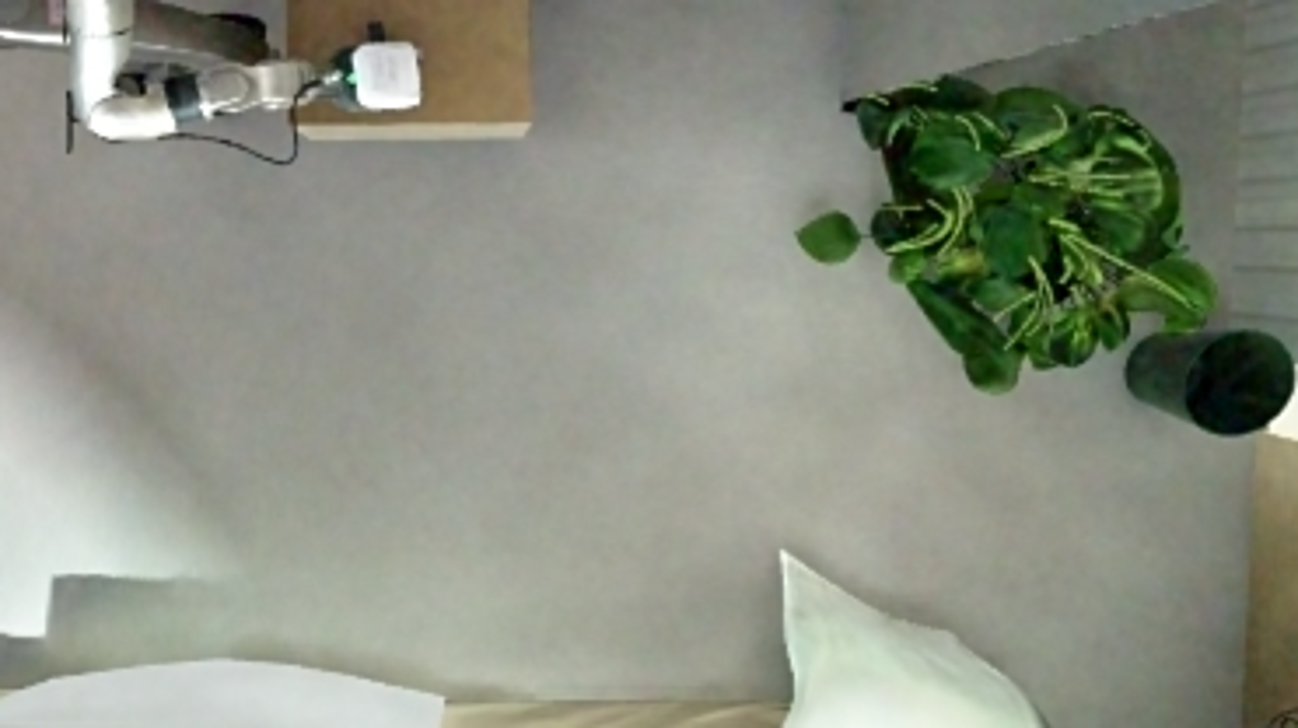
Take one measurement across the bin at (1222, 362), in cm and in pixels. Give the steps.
True size: about 29.6 cm
Edges: (1126, 383), (1293, 383)
Apparent size = 1293 - 1126 = 167 px
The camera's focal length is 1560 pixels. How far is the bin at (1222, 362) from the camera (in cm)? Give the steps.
Depth = focal length * true size / apparent size = 1560 * 29.6 / 167 = 276.5 cm
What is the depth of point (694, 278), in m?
2.671
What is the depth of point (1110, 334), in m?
2.435
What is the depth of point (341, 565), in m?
2.524
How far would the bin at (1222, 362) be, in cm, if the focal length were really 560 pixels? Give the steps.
Depth = focal length * true size / apparent size = 560 * 29.6 / 167 = 99.3 cm
